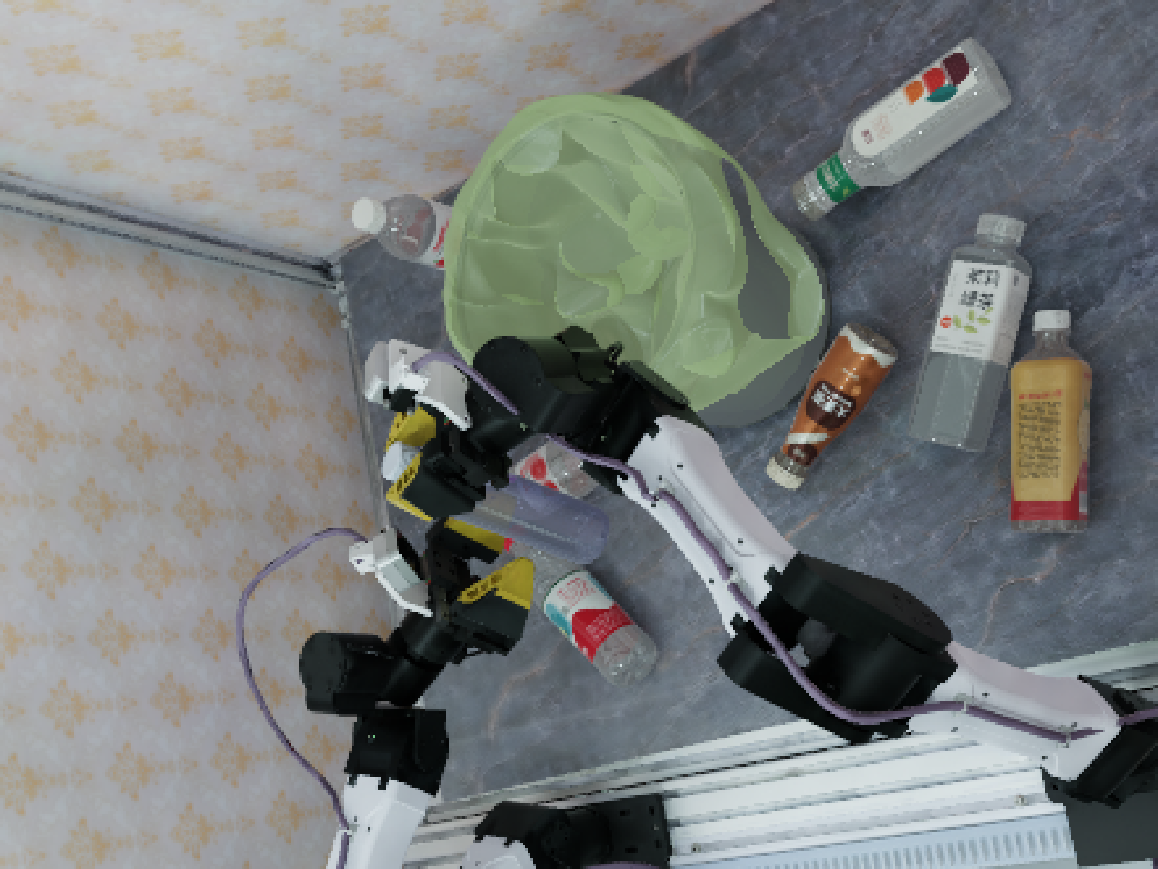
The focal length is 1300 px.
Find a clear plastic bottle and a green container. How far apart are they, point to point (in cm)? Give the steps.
Clear plastic bottle: at (424, 245), depth ≈ 133.7 cm
Green container: at (647, 276), depth ≈ 127.0 cm
Difference across the image ≈ 23.5 cm
Depth difference = 133.7 - 127.0 = 6.7 cm
Straight-line distance = √(difference across the image² + depth difference²) = √(23.5² + 6.7²) = 24.4 cm
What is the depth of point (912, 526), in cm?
121.1
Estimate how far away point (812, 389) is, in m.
1.207
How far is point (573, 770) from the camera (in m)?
1.444
